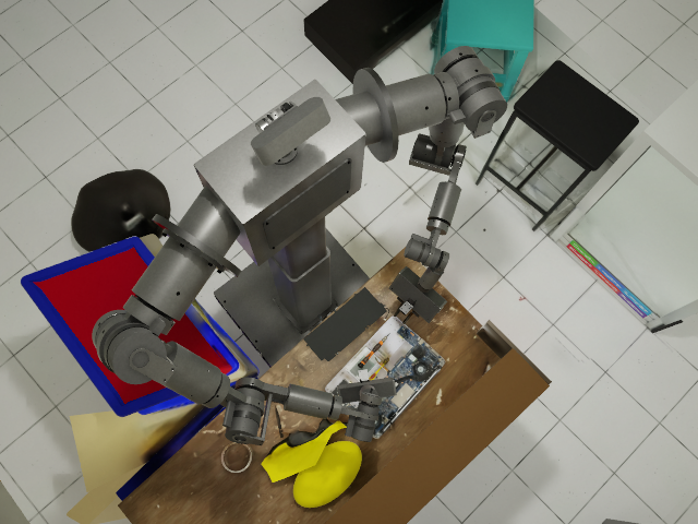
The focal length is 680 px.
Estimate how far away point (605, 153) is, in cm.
266.6
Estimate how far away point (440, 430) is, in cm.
199.2
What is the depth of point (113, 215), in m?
2.98
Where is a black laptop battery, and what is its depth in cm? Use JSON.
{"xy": [349, 323], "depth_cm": 225.0}
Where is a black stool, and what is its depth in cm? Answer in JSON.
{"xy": [561, 119], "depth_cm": 270.8}
